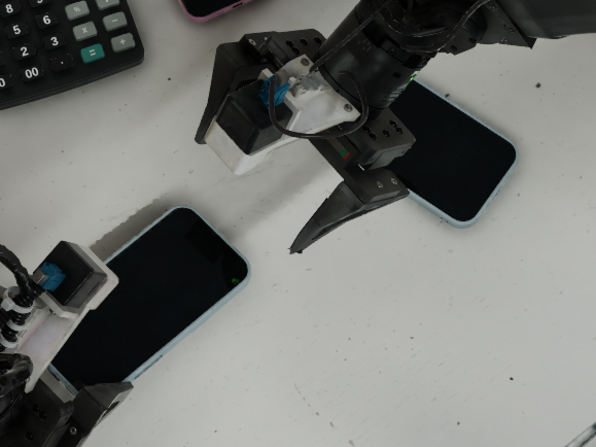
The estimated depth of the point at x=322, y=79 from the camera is 1.3 m.
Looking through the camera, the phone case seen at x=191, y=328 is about 1.5 m away.
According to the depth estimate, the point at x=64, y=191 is 1.5 m from the camera.
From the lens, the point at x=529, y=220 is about 1.5 m away.
